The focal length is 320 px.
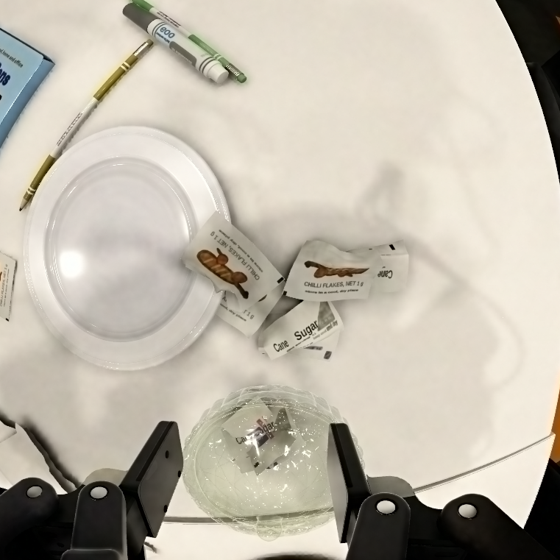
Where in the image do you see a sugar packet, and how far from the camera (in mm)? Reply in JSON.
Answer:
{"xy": [396, 273], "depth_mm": 212}

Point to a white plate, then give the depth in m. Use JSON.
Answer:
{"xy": [112, 233], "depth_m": 0.217}

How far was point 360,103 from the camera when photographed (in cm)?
20.8

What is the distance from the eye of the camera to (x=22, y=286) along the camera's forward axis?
0.22 meters

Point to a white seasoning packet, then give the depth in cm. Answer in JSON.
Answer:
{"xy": [230, 260], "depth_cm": 20.6}

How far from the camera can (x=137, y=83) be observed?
20.7cm

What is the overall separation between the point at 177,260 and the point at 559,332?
0.36 meters

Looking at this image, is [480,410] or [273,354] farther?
[480,410]

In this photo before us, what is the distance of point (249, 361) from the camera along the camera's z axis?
22.8 centimetres

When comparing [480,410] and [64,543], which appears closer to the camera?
[64,543]

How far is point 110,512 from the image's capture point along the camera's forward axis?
0.161 feet

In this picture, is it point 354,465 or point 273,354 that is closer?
point 354,465

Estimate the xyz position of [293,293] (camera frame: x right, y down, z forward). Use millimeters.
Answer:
(9, 9, 207)

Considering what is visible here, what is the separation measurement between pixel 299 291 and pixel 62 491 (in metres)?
0.33

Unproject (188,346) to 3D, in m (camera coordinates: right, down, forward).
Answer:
(-0.066, 0.047, 0.214)

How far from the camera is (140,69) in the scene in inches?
8.08

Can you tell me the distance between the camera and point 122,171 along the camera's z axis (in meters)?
0.21

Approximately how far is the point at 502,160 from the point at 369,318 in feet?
0.60

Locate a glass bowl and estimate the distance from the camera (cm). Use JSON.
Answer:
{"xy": [250, 391], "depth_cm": 18.6}

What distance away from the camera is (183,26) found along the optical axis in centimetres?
20.1

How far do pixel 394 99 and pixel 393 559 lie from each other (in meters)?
0.26
